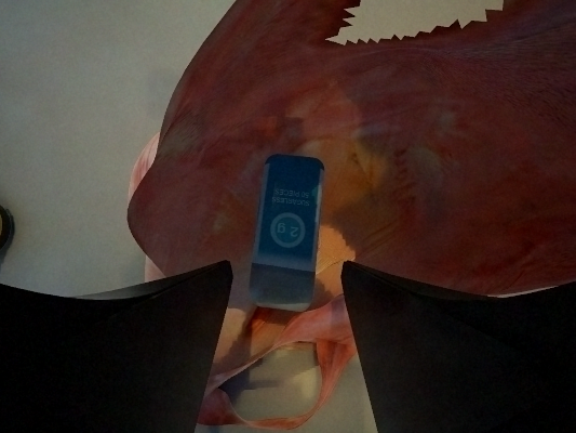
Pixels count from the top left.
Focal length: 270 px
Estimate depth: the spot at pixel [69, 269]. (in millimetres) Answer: 206
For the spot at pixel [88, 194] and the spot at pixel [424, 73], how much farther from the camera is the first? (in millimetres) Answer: 45
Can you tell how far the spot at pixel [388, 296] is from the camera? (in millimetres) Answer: 70
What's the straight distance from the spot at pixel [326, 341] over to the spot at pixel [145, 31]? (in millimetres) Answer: 301
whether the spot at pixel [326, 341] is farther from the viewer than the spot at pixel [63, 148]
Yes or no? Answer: no
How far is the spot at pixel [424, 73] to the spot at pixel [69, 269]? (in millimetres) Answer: 289
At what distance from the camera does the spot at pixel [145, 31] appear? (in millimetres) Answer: 243
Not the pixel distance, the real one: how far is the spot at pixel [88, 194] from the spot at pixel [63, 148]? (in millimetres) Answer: 45
